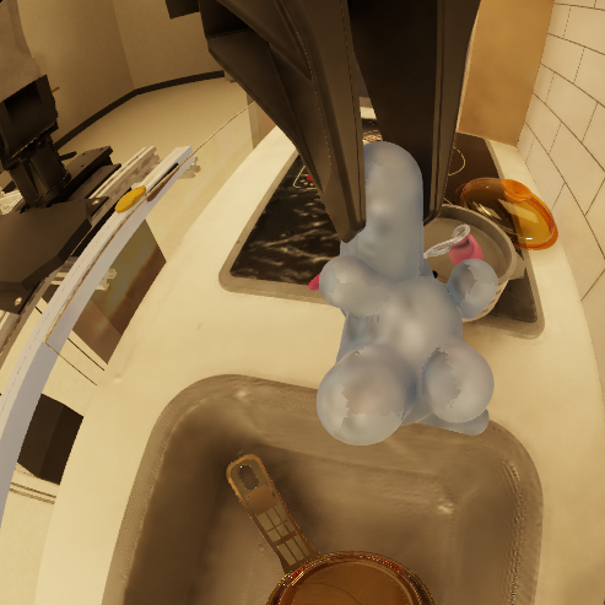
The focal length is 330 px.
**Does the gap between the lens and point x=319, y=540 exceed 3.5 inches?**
yes

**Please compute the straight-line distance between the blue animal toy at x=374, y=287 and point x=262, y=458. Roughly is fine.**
6 inches

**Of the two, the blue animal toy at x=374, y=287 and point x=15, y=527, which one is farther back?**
point x=15, y=527

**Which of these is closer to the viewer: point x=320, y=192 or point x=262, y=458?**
point x=320, y=192

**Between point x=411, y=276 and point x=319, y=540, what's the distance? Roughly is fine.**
6 inches

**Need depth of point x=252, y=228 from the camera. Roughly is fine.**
9 inches

